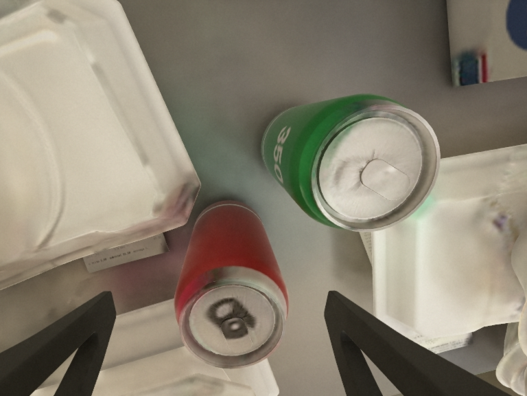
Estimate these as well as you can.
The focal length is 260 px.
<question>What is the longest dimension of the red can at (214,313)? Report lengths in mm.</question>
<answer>116</answer>
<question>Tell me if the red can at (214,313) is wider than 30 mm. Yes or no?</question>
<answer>yes</answer>
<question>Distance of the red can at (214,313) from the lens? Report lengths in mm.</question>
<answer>132</answer>
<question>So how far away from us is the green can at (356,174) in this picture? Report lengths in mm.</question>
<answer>112</answer>
